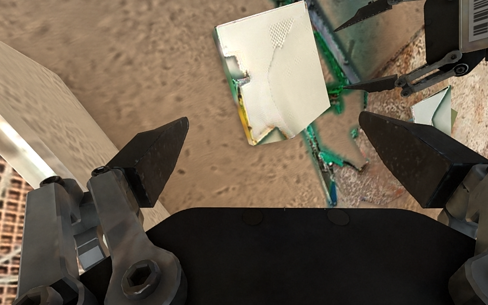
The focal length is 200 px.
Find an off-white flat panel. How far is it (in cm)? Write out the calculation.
Pixel: (260, 72)
Edge pixels: (257, 13), (294, 137)
Size in pixels = sqrt((294 - 257)**2 + (137 - 13)**2) = 129 px
Physical size ~ 16.7 cm
Depth = focal length * physical size / size in pixels = 200 * 16.7 / 129 = 25.9 cm
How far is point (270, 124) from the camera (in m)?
0.284
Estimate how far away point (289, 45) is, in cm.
27.4
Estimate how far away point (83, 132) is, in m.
0.189
